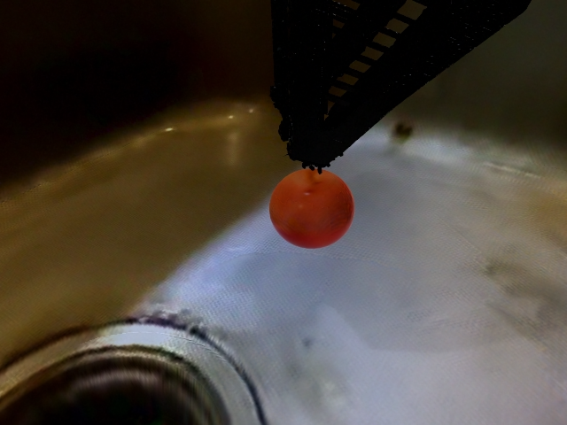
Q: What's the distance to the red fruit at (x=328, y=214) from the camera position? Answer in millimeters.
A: 175
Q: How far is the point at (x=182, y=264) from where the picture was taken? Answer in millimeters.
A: 196
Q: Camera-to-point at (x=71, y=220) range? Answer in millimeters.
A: 228
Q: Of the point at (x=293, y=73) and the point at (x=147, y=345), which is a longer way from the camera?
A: point at (x=147, y=345)
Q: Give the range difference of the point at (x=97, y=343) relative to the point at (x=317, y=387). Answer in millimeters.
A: 23
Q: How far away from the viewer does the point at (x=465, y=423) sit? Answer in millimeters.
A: 123
